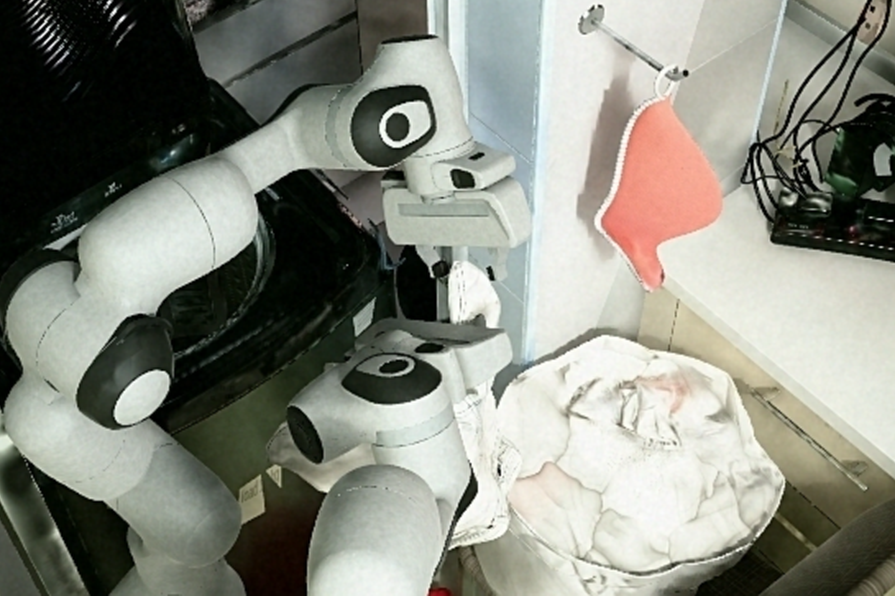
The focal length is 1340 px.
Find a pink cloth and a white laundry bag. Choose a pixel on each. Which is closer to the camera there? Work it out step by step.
Pink cloth: at (652, 184), depth ~ 164.1 cm
White laundry bag: at (506, 565), depth ~ 209.3 cm
Comparison: 164.1 < 209.3
Closer: pink cloth
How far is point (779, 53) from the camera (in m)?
2.32
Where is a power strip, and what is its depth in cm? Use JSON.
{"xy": [861, 224], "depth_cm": 202.4}
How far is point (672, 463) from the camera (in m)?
1.97
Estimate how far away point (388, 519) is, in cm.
111.6
